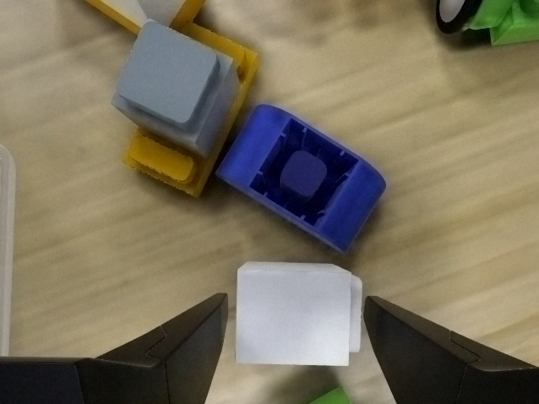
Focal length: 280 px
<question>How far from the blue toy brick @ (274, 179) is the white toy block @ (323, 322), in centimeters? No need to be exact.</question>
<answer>6</answer>
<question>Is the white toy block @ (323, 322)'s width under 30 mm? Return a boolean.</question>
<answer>False</answer>
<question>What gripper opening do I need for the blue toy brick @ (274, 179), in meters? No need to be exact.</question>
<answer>0.03</answer>
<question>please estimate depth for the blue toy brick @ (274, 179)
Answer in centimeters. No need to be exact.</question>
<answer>12</answer>
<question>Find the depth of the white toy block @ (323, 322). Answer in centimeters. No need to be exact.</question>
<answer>9</answer>
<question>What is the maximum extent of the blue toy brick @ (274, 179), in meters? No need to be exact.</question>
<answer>0.06</answer>
